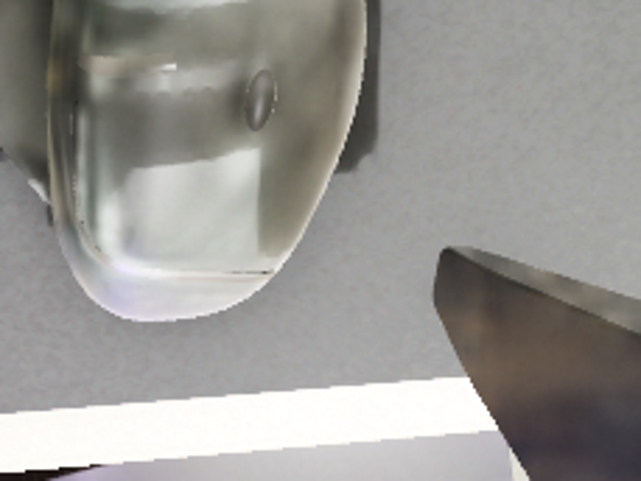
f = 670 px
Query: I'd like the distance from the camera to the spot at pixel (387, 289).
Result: 19.1cm
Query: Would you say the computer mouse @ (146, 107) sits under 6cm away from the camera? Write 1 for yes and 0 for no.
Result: 0
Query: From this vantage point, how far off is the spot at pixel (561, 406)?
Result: 9.6cm
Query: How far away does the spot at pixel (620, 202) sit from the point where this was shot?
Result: 20.3cm
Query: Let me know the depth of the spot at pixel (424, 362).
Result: 20.2cm
